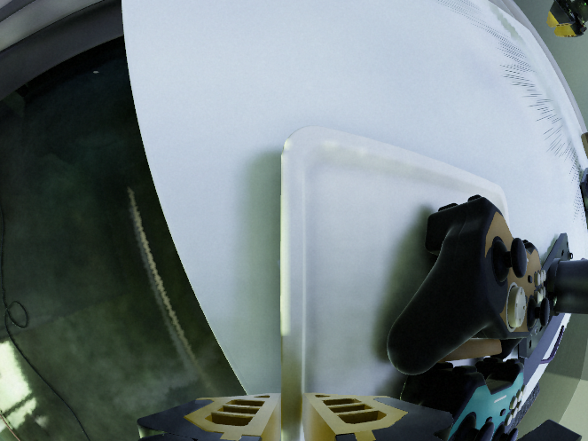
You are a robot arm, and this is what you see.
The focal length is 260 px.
How far is the copper black game controller at pixel x=472, y=292 away from the spot at x=212, y=280, in centimetres? Leave out the unit.
11.6
How far does the camera sit from the spot at x=497, y=211, in centimetres? Leave out the unit.
10.3
Let me check the distance from the spot at x=374, y=345 to the spot at x=304, y=35. (in centimetres) Leave out the unit.
20.1
Which of the copper black game controller at pixel x=472, y=292 and the spot at x=198, y=379 is the camera farther from?
spot at x=198, y=379
For this image, determine the depth of the spot at x=212, y=280. (in centimetres) Leave out the unit.
11.5
